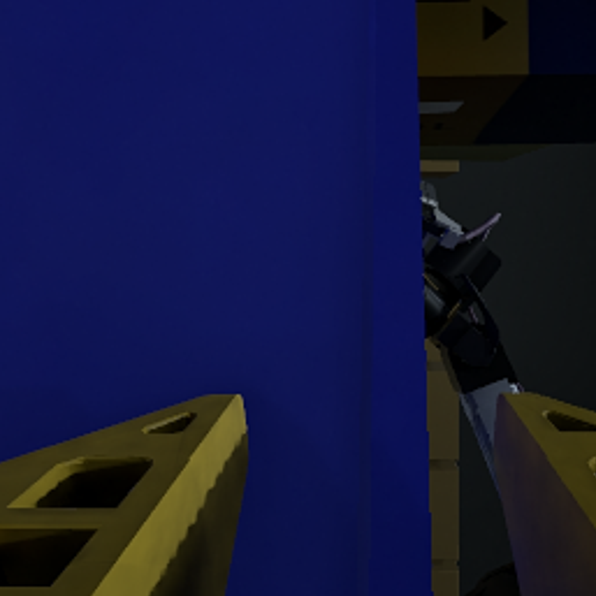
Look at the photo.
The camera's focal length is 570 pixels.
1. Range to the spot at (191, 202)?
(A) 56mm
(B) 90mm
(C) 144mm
C
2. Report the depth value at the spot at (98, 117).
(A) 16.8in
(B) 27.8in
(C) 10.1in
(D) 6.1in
D
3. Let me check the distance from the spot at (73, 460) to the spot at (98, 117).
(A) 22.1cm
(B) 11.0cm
B
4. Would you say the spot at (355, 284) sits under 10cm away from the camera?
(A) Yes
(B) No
B
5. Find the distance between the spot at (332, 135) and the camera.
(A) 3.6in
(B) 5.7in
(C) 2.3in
B
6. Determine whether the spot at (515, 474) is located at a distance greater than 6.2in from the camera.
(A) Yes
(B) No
B
